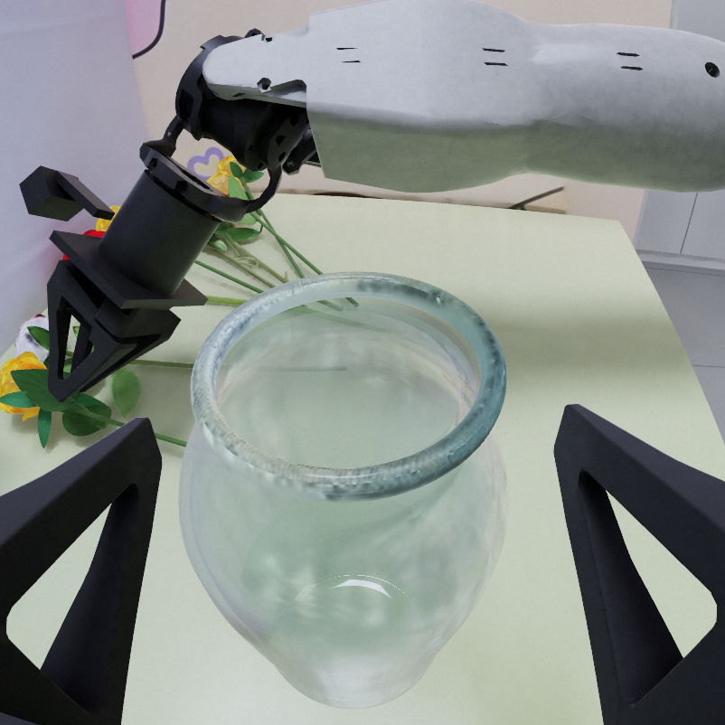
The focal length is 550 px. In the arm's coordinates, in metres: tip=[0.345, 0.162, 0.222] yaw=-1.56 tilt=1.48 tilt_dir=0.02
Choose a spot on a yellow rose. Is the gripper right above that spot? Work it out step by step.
Yellow rose: at (23, 388)
Going straight down, the gripper lands at: (363, 678)
Error right in the image ≈ -0.230 m
Error up in the image ≈ 0.155 m
Image right, in the arm's axes = (cos(yaw), sin(yaw)) = (cos(-1.56), sin(-1.56)) = (0.011, -1.000)
Image up, in the arm's axes = (-sin(yaw), cos(yaw)) = (1.000, 0.011)
Move = error right × image right + error up × image up = -0.230 × (0.011, -1.000) + 0.155 × (1.000, 0.011) = (0.152, 0.232) m
New position = tip + move = (0.345, 0.162) + (0.152, 0.232) = (0.497, 0.394) m
Length of the move = √(0.152² + 0.232²) = 0.277 m
Lined up (within 0.02 m)? 0.277 ≥ 0.02, so no
